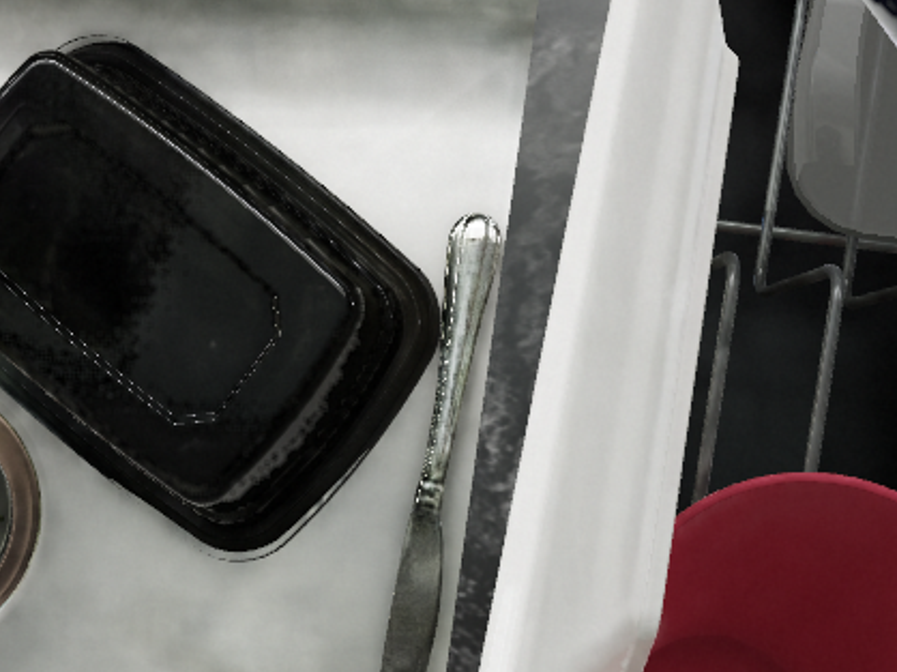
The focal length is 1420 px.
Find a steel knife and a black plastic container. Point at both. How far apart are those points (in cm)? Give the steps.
Steel knife: pixel (415, 627), depth: about 58.5 cm
Black plastic container: pixel (254, 408), depth: about 55.1 cm
Gap in the image plane: about 10.8 cm
Depth gap = 58.5 - 55.1 = 3.4 cm
Distance = sqrt(gap in the image plane^2 + depth gap^2) = sqrt(10.8^2 + 3.4^2) = 11.3 cm
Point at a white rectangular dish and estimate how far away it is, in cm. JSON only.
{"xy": [591, 378], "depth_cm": 19.9}
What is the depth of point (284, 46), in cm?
61.2
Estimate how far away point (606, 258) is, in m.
0.206
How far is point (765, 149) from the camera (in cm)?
42.5
